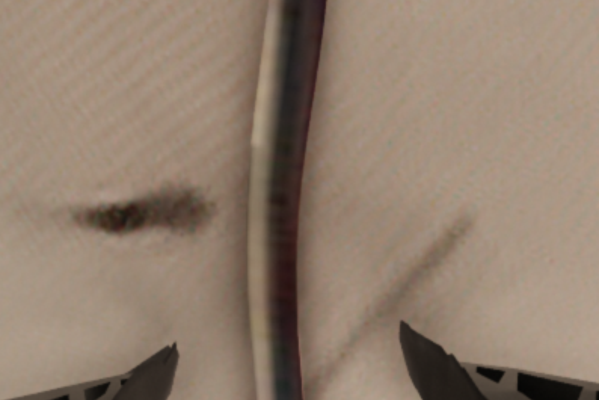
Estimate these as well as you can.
(1) Does the ray from the fingers go within 4 centimetres of the point at (x=47, y=46)? Answer yes or no.
Solution: No
(2) Please estimate how far the point at (x=530, y=189) lies ahead of the gripper tips along its pointing axis. Tell me briefly.
Solution: Approx. 0.7 centimetres.
(3) The point at (x=530, y=189) is the target. How far do I shift sideways and vertically to align? Tell me briefly.
Solution: 5.2 centimetres right and 3.1 centimetres up, then it's aligned.
(4) Along the tool's pointing axis, how far past the tip is the point at (x=47, y=46)? Tell me briefly.
Solution: About 0.8 centimetres along the axis.
